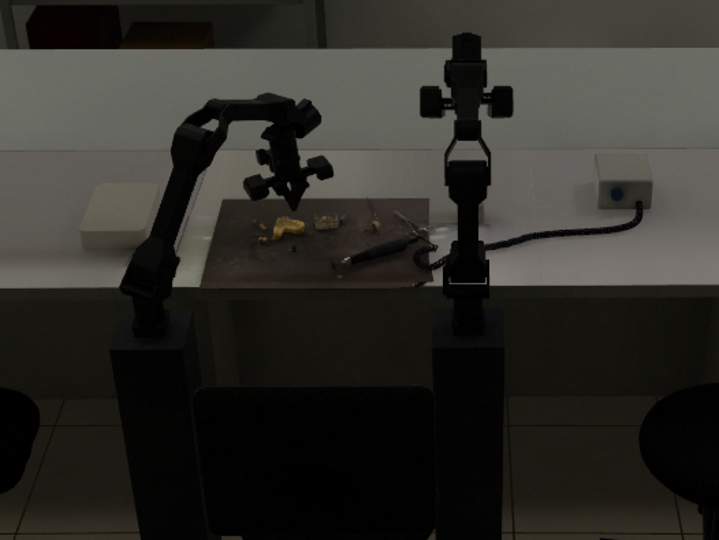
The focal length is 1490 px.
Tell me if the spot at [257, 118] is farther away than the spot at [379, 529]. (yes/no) Yes
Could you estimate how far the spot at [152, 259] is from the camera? ~2.87 m
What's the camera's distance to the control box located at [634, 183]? ~3.24 m
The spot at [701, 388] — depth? ~3.14 m
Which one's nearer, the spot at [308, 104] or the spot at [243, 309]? The spot at [308, 104]
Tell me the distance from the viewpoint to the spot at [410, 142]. ~3.59 m
